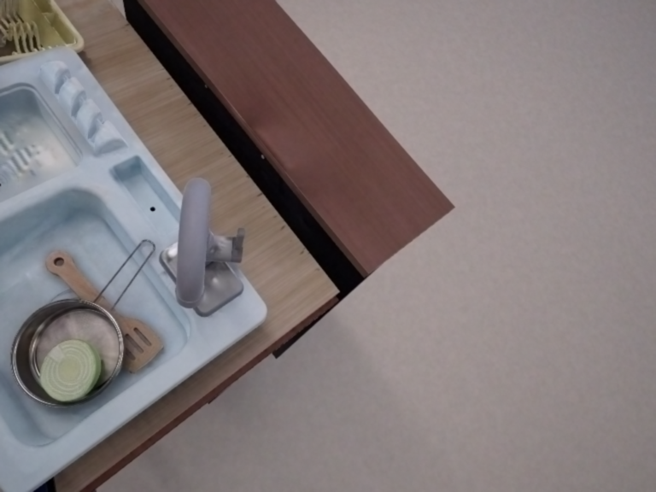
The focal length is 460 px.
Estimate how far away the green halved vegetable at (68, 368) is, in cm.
43.6
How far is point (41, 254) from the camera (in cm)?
50.0
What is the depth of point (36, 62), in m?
0.52
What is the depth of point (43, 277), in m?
0.49
